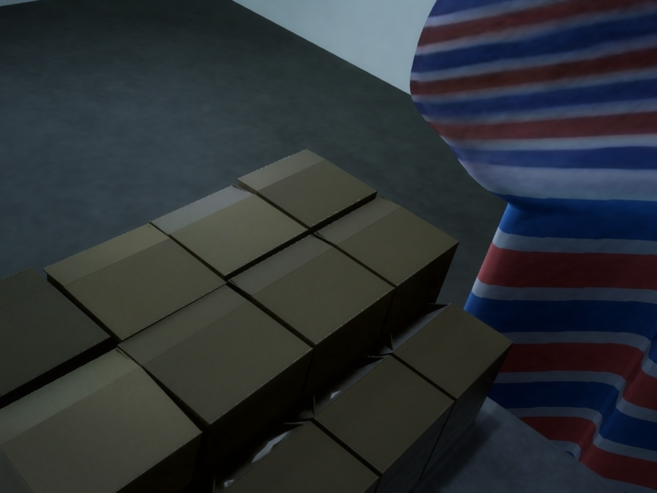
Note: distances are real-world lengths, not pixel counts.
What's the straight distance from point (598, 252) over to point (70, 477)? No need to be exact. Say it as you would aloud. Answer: One hundred nineteen centimetres.
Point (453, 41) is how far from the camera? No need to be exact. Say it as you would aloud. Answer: One hundred seventeen centimetres.
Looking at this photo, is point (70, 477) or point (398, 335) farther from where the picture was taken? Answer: Point (398, 335).
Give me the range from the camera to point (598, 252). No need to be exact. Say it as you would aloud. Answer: One hundred fifty-six centimetres.
